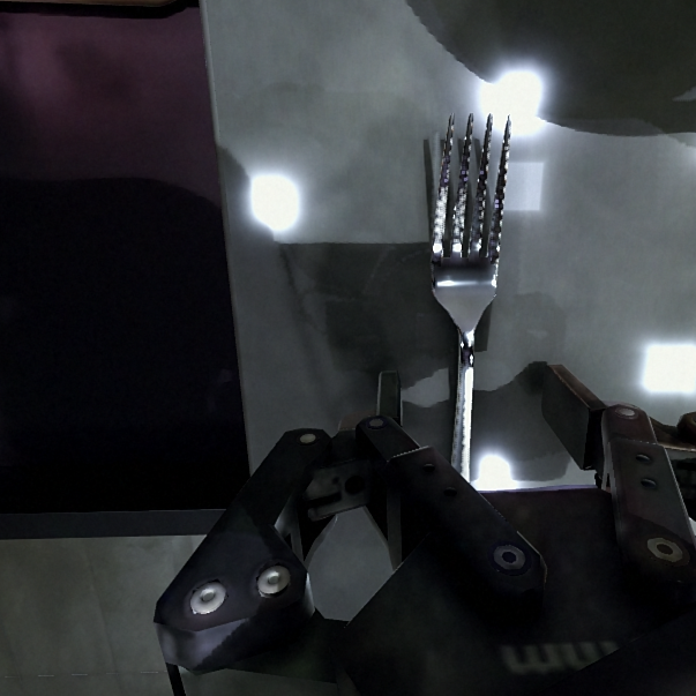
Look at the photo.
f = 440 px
Q: Does point <162, 212> lie on the left-hand or right-hand side of the gripper?
A: left
Q: How much does the wrist need to advance for the fingertips to be even with point <162, 212> (centimeters)? Number only.
A: 13
Q: To aim straight at point <162, 212>, how far up or down in the gripper's frame should the gripper travel (centimeters)? Number only. Use signs: + is down.
A: -6
